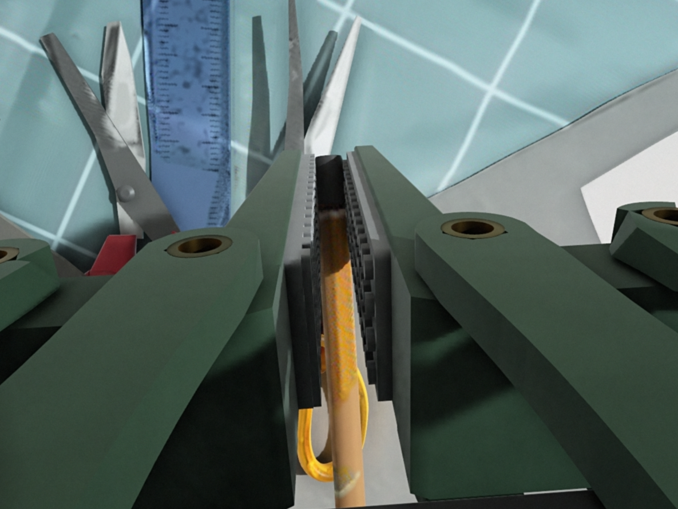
| depth at the red-handled scissors @ [118, 117] | 7.3 in |
| lens-to-orange-handled scissors @ [327, 121] distance | 7.1 in |
| depth of the surface at [573, 304] | 1.3 in |
| the surface at [39, 315] observed depth | 1.8 in |
| deeper of the surface at [295, 337] and the surface at [328, 91] | The surface at [328, 91] |
| the surface at [163, 257] z distance from camera | 1.8 in |
| measured distance the orange-handled scissors @ [327, 121] to the surface at [328, 91] | 0.4 in |
| d(the surface at [573, 304], the red-handled scissors @ [118, 117]) | 7.4 in |
